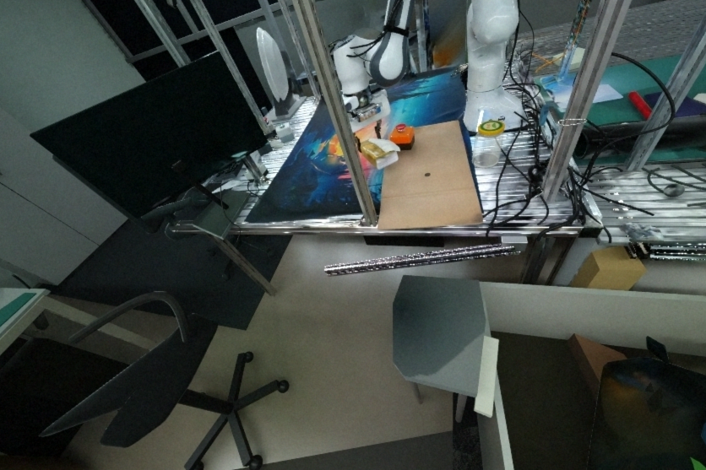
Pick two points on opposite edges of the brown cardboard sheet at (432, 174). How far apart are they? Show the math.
Real size ≈ 28.6 cm
Edge pixels: (383, 177), (471, 172)
Size in pixels = √((471 - 383)² + (177 - 172)²) = 88 px
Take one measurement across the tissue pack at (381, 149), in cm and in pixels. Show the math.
Real size ≈ 11.6 cm
Edge pixels: (365, 158), (395, 143)
Size in pixels = √((395 - 365)² + (158 - 143)²) = 34 px
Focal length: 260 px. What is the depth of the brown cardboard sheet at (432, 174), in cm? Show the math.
Depth = focal length × real size / size in pixels = 260 × 28.6 / 88 = 84.5 cm
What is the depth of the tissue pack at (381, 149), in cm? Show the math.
Depth = focal length × real size / size in pixels = 260 × 11.6 / 34 = 88.7 cm
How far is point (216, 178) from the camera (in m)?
1.283
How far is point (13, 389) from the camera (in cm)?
104.9
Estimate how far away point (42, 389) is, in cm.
112.2
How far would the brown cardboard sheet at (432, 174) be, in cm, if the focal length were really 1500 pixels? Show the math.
Depth = focal length × real size / size in pixels = 1500 × 28.6 / 88 = 487.5 cm
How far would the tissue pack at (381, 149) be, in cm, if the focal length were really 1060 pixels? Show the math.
Depth = focal length × real size / size in pixels = 1060 × 11.6 / 34 = 361.6 cm
